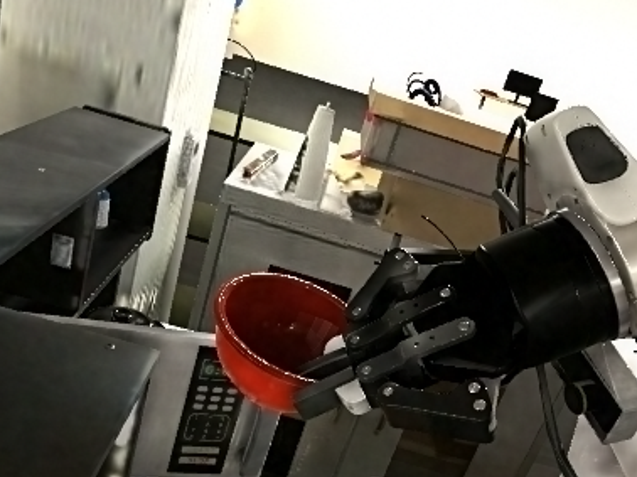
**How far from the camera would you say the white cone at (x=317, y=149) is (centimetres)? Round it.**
139 centimeters

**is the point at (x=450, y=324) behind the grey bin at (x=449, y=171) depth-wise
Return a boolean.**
false

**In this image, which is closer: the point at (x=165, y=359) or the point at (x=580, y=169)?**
the point at (x=580, y=169)

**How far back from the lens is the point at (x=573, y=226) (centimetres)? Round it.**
33 centimeters

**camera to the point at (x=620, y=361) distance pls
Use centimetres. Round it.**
37 centimeters

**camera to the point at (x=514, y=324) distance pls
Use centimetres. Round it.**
33 centimeters

